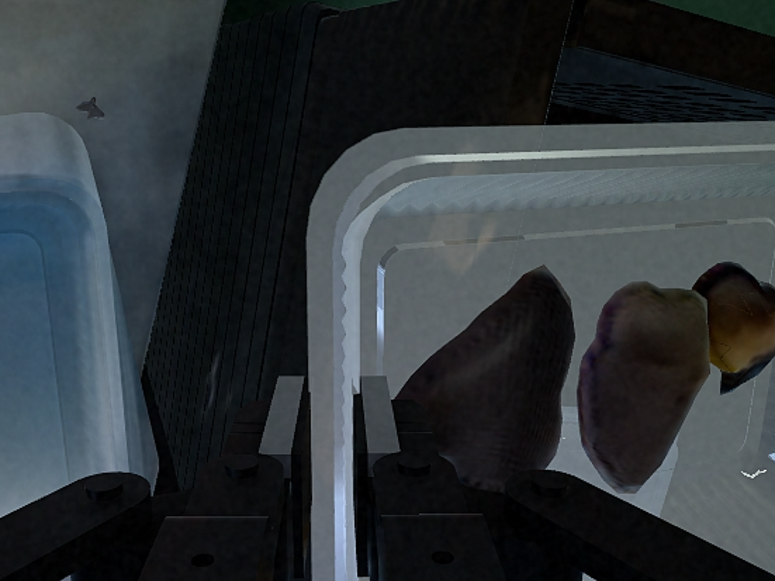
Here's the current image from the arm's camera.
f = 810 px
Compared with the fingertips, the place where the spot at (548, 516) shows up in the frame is lower.
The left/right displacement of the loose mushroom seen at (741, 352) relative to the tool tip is 10.6 cm right.
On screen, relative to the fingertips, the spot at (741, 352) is higher.
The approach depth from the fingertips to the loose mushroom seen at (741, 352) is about 5.6 cm.
